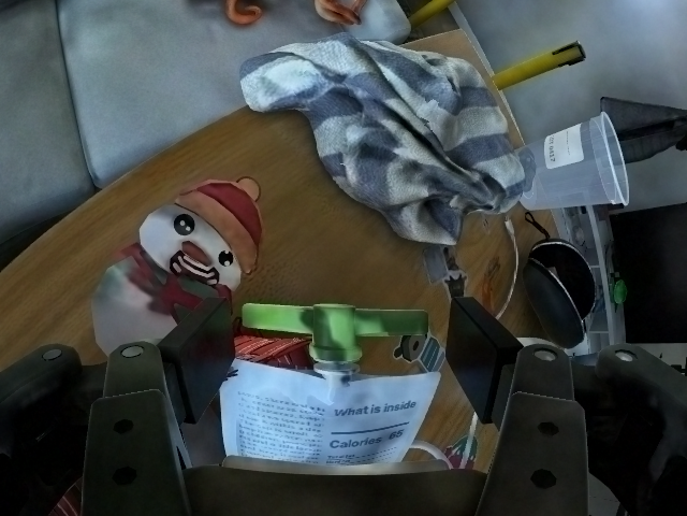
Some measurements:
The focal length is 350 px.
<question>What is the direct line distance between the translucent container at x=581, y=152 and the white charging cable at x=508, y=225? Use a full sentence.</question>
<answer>As the crow flies, the translucent container at x=581, y=152 to the white charging cable at x=508, y=225 is 124 mm.</answer>
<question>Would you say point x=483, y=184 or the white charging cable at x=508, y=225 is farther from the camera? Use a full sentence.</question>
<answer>Between the white charging cable at x=508, y=225 and point x=483, y=184, the one that lies farther from the camera is the white charging cable at x=508, y=225.</answer>
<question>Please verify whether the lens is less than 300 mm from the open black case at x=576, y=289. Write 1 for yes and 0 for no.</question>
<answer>0</answer>
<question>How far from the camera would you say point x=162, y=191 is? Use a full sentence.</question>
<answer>The estimated depth of point x=162, y=191 from the camera is 180 mm.</answer>
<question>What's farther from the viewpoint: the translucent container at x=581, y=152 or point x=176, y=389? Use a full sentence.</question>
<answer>Depth comparison of the translucent container at x=581, y=152 and point x=176, y=389: the farther is the translucent container at x=581, y=152.</answer>
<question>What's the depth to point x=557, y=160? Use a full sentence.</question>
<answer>Seen from the camera, point x=557, y=160 lies at a depth of 345 mm.</answer>
